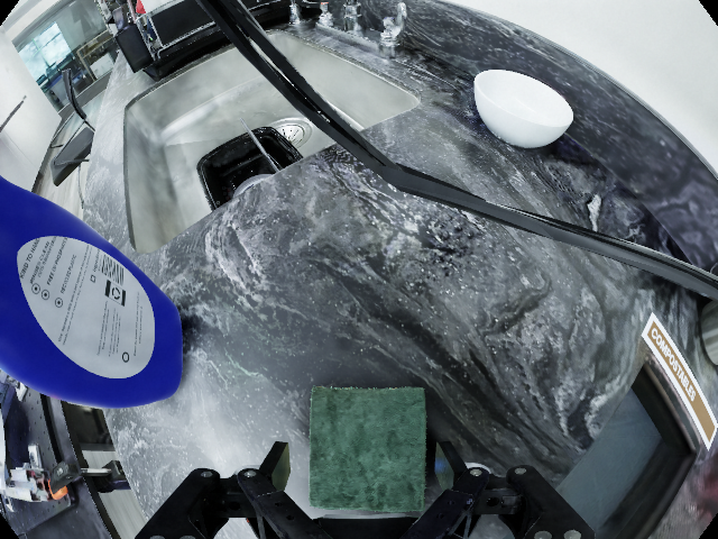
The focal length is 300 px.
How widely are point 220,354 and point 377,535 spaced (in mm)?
171

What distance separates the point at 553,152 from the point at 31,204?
444mm

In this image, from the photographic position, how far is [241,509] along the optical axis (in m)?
0.091

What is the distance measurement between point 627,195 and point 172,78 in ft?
2.828

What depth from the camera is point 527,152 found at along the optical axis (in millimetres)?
278

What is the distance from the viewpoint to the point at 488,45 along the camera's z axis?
303 mm

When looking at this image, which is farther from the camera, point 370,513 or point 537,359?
point 537,359

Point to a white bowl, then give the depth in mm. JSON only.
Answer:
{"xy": [535, 113], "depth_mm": 290}

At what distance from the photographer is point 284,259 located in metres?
0.233

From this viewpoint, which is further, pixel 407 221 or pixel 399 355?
pixel 407 221

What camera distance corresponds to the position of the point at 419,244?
0.231 m

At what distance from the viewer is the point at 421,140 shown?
28.9cm

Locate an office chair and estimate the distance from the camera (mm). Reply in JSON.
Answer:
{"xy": [54, 160], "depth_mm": 950}

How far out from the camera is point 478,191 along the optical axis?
0.253 metres

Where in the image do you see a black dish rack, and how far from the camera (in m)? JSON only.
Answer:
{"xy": [196, 43], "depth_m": 0.460}

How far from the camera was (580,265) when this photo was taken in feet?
0.697

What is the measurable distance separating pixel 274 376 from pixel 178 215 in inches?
15.89

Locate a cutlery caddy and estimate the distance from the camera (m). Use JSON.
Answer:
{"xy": [129, 46], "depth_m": 0.374}

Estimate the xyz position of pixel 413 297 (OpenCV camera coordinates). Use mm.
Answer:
(39, 20, 212)

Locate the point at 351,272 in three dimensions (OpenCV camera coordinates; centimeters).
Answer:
(-0.5, 0.2, 22.4)

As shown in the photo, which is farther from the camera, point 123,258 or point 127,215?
point 127,215
